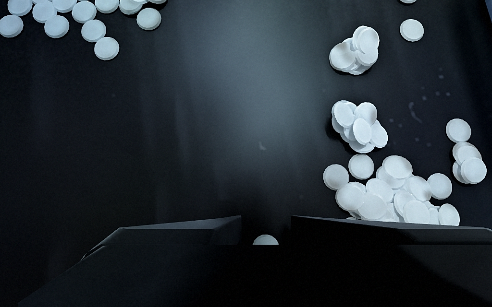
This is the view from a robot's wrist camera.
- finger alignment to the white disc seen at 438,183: 11 centimetres right; 2 centimetres up
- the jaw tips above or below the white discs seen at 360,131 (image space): below
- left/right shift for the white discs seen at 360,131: 5 centimetres right
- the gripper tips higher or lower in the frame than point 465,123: lower
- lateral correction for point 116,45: 9 centimetres left
